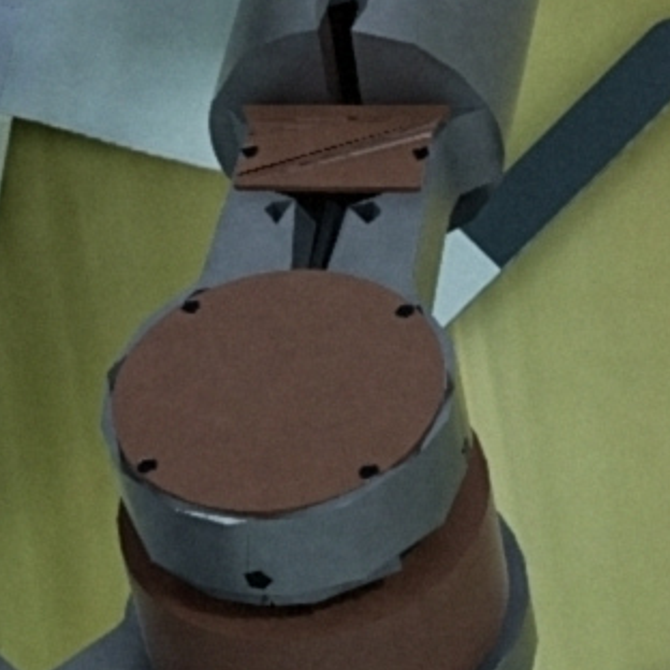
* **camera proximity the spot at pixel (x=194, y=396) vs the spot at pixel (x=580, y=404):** the spot at pixel (x=194, y=396)
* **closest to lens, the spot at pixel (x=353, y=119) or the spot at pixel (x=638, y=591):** the spot at pixel (x=353, y=119)
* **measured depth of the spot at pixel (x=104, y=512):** 131 centimeters
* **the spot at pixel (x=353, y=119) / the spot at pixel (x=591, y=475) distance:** 46 centimeters
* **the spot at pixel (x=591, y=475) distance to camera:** 132 centimeters
